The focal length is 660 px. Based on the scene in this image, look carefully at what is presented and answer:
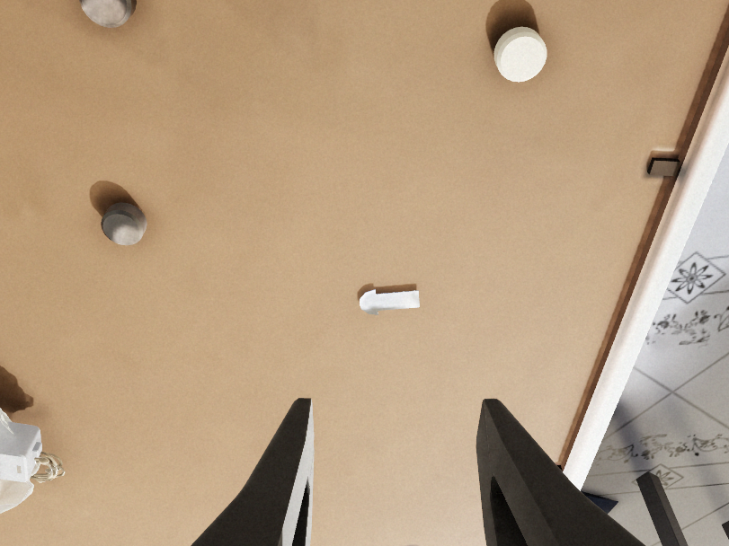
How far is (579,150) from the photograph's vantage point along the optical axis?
6.93 inches

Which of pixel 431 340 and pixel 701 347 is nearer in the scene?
pixel 431 340

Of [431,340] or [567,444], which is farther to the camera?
[567,444]

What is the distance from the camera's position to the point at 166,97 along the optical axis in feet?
0.547

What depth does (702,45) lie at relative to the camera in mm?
160

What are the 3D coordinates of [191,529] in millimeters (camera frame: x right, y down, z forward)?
(-74, 109, 277)

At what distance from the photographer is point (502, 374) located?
0.224 metres

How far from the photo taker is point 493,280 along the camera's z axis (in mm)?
201

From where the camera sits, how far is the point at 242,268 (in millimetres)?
198

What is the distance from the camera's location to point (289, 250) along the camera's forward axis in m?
0.194

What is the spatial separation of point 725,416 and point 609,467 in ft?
0.951

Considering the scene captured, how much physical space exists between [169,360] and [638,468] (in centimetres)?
165.4

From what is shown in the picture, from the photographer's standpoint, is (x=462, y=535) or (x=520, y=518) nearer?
(x=520, y=518)

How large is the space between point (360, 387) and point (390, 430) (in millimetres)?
25

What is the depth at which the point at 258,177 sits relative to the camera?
7.08 inches

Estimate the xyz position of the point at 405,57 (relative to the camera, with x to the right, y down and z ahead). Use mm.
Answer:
(10, -52, 161)

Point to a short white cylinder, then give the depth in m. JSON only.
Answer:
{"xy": [527, 44], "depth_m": 0.154}

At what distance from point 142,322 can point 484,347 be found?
0.111m
